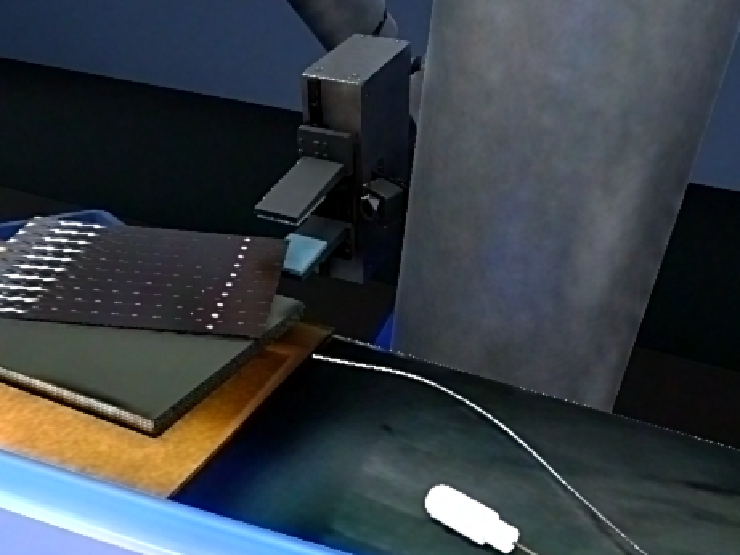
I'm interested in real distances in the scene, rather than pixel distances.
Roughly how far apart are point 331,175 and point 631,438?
10.06 inches

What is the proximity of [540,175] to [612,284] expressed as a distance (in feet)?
0.250

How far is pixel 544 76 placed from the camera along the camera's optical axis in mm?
355

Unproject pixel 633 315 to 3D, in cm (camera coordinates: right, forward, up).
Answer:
(15.2, 42.2, -2.4)

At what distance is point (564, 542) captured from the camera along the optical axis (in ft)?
0.842

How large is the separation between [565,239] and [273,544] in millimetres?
287

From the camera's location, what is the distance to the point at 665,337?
2.121 meters

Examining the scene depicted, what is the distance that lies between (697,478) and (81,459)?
0.837 feet

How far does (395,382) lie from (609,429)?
0.102m

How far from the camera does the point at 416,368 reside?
1.200 feet

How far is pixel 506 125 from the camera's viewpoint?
0.370 metres

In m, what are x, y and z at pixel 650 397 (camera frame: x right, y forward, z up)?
(0.708, 1.799, -0.307)

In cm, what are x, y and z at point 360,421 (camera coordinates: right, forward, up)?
(-0.4, 31.8, -6.5)

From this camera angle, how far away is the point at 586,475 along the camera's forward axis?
296 millimetres

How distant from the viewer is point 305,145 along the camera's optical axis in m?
0.500

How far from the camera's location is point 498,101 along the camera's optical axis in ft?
1.212

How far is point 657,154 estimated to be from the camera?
1.220 ft

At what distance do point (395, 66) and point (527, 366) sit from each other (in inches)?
9.12
